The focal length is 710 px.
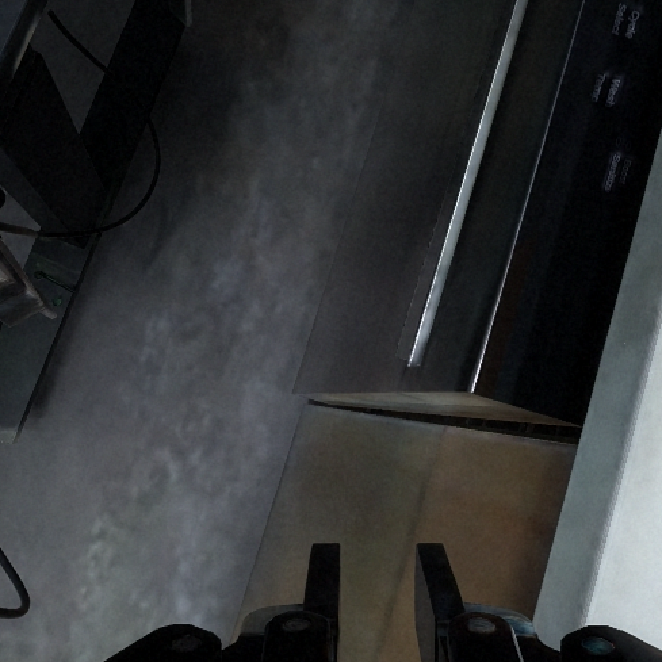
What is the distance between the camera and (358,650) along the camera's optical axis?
1.406 ft

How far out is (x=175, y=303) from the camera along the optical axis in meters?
1.047

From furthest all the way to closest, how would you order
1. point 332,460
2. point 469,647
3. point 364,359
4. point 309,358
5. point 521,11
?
point 309,358
point 332,460
point 364,359
point 521,11
point 469,647

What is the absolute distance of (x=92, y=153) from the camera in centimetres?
94.7

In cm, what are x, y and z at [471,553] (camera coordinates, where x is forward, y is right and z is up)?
(30.6, 6.2, -9.7)

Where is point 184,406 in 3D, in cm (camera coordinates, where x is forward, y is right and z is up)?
(103.8, -21.3, -11.2)

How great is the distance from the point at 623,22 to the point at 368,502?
34.4 centimetres

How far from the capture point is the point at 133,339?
3.387ft

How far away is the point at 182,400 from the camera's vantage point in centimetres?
103.8

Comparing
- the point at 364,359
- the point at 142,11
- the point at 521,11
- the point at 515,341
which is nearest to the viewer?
the point at 515,341

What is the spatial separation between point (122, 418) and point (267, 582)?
358 millimetres

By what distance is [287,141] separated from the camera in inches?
43.24

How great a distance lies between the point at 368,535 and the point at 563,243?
0.913 ft

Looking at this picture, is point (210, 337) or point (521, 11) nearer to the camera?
point (521, 11)

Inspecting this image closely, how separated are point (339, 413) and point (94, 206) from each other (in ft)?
1.399

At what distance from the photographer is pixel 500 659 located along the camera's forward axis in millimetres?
111

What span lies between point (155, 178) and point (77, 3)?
1.731 feet

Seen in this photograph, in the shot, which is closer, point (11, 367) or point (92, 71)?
point (11, 367)

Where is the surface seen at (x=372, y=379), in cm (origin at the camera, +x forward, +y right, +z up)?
(45.1, 2.7, -3.1)

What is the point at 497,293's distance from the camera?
0.272 m

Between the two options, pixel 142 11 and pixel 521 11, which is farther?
pixel 142 11

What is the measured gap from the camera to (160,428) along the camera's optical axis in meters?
1.029

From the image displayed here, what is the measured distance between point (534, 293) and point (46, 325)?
78.2 cm
